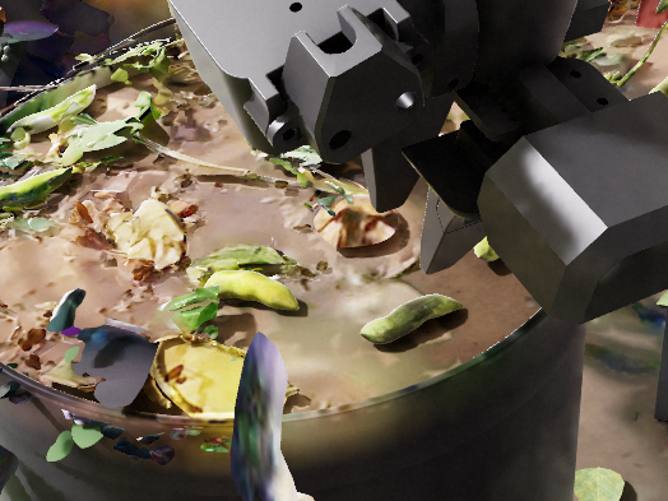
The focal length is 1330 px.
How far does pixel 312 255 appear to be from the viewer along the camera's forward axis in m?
0.509

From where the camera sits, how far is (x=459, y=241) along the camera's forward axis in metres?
0.410

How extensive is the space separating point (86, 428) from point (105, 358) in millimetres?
26

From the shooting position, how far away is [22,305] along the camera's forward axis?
1.617 feet

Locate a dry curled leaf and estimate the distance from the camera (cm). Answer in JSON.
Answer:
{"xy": [166, 232], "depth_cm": 51.6}

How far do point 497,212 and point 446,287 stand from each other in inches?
6.35

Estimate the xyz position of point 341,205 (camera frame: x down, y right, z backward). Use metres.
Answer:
(-0.017, 0.003, -0.517)

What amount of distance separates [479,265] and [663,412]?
41.4 centimetres

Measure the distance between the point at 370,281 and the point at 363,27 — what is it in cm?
20.5

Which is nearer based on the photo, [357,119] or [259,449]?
[259,449]

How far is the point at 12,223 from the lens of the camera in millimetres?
531

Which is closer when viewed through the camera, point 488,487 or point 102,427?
point 102,427

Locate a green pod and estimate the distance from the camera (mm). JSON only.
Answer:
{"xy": [420, 306], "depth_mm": 468}

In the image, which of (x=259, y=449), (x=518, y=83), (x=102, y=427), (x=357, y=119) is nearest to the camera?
(x=259, y=449)

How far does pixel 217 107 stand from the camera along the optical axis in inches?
23.65

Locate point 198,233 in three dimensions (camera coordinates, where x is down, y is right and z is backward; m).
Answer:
(-0.007, -0.054, -0.524)

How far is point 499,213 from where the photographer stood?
330 millimetres

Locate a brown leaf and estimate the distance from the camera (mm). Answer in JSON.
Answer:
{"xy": [351, 233], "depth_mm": 507}

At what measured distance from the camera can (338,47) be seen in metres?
0.316

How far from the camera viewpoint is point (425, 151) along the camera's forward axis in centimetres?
36.5
